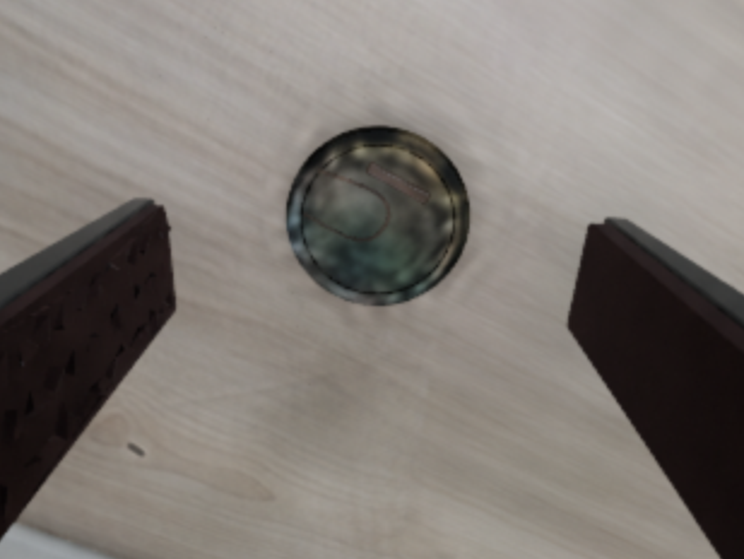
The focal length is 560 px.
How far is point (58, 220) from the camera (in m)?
0.15
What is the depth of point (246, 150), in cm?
14.4
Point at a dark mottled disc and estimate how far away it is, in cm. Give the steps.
Location: (403, 227)
Endpoints: (286, 215), (468, 215)
Span in pixels = 468 − 286 = 182 px
Actual span ≈ 4.8 cm
Depth = focal length × actual span ÷ span in pixels = 560 × 4.8 ÷ 182 = 14.8 cm
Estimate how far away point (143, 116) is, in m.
0.14
